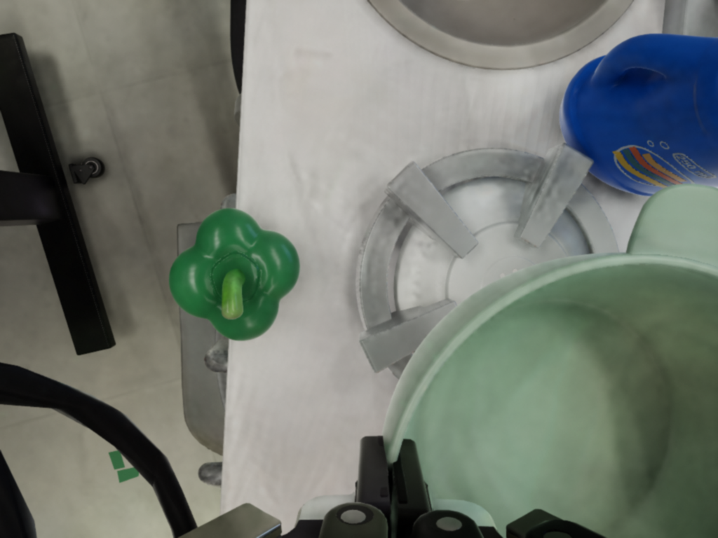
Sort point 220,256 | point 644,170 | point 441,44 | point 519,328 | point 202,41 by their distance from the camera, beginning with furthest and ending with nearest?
point 202,41
point 441,44
point 644,170
point 220,256
point 519,328

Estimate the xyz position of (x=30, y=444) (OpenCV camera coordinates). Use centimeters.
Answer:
(-68.8, 36.8, 113.7)

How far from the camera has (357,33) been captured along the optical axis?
25.4cm

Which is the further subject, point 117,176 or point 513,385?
point 117,176

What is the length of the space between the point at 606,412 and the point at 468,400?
4.6 cm

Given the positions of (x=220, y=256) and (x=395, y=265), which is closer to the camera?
(x=220, y=256)

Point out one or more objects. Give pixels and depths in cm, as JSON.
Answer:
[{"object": "green bell pepper", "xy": [247, 291], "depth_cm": 20.2}, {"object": "caster", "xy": [89, 167], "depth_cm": 107.1}]

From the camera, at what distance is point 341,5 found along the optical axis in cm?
25.2

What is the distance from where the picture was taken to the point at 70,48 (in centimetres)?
106.8

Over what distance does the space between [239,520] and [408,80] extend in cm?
21.5

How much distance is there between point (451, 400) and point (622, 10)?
215 millimetres

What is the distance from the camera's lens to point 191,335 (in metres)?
0.495

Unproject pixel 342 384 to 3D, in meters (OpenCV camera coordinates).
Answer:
(-0.008, 0.057, 0.267)

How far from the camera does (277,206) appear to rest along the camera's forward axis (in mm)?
257

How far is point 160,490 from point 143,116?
1.114m

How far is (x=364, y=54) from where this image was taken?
0.255 metres

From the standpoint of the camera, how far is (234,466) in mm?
265

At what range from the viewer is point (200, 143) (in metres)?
1.105
